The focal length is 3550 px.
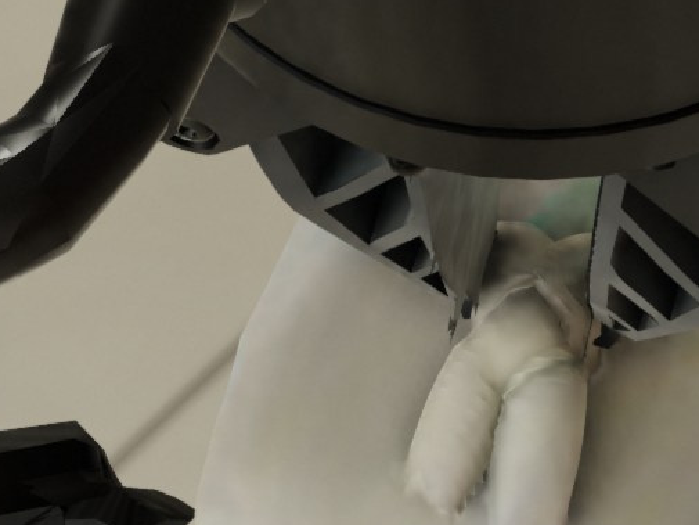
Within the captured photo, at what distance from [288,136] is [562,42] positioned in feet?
0.27

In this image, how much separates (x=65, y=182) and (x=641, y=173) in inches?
4.95

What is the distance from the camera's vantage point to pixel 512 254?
1.206 ft

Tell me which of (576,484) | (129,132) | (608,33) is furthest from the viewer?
(576,484)

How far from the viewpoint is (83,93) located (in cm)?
18.2

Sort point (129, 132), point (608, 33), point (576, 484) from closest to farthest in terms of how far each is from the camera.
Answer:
point (129, 132) < point (608, 33) < point (576, 484)

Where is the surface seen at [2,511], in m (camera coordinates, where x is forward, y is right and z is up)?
(0.497, -0.049, -0.035)

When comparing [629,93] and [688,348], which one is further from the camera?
[688,348]

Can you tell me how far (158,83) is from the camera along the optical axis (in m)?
0.18

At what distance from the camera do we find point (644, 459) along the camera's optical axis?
0.37 meters

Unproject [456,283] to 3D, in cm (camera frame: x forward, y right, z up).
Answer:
(35.4, 1.1, -0.2)

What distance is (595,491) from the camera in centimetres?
37.2

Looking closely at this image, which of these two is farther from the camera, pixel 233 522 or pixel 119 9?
pixel 233 522

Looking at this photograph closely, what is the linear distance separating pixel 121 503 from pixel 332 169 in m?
0.17

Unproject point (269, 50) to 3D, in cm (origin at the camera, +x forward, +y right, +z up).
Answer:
(27.1, -0.6, 1.6)

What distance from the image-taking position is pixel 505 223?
374mm

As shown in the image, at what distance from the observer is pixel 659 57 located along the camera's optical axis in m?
0.26

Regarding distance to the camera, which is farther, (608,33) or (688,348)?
(688,348)

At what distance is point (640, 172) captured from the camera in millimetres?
300

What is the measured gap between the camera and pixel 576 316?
0.36 metres

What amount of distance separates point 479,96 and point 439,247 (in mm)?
79

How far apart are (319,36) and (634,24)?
2.4 cm
